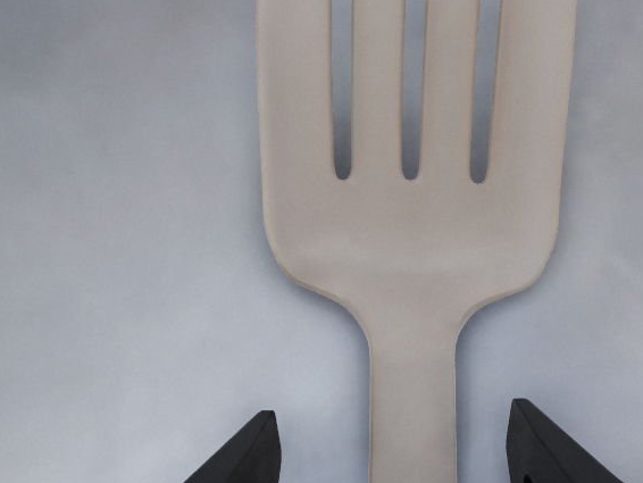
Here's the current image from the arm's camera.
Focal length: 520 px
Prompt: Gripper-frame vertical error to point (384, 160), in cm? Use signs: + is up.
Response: 4.2

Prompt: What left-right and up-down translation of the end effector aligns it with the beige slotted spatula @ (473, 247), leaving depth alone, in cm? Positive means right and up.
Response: 2.1, 2.2

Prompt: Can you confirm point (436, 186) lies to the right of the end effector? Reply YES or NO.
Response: YES

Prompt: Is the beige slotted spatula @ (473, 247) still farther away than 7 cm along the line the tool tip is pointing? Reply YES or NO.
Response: NO

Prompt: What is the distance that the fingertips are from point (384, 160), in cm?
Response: 6.4

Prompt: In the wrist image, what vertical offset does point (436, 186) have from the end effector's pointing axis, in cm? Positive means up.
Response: 3.6

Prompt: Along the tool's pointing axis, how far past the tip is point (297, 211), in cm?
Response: 4.5

